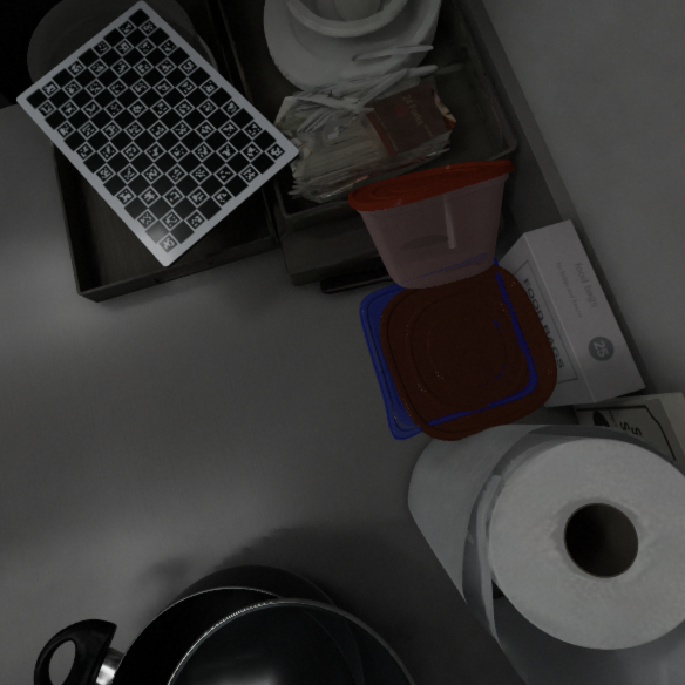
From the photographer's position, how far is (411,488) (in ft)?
1.704

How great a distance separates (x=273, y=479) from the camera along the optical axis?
550mm

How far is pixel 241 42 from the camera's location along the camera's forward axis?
61.0 centimetres

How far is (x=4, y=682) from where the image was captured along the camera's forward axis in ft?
1.719

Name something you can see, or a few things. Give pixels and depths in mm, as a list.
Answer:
- long white box (554, 273): 455 mm
- reddish-brown lid (440, 351): 479 mm
- round container (420, 245): 429 mm
- checkered calibration board (141, 83): 533 mm

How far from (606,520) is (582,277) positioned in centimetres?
25.0

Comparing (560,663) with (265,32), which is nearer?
(560,663)

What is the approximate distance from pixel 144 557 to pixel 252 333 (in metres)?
0.297

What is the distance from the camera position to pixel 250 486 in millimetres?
549

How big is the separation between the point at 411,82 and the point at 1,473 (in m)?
0.695

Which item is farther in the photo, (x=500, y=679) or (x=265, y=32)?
(x=265, y=32)

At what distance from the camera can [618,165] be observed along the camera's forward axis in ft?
1.329

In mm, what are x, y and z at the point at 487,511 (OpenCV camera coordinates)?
(86, 101, 271)

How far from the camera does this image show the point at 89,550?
545mm

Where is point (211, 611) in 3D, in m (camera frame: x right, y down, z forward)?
(-0.152, 0.311, 0.525)

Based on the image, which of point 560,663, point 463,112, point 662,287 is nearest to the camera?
point 560,663

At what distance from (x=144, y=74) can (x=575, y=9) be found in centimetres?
46.8

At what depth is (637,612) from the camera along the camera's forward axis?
0.844 feet
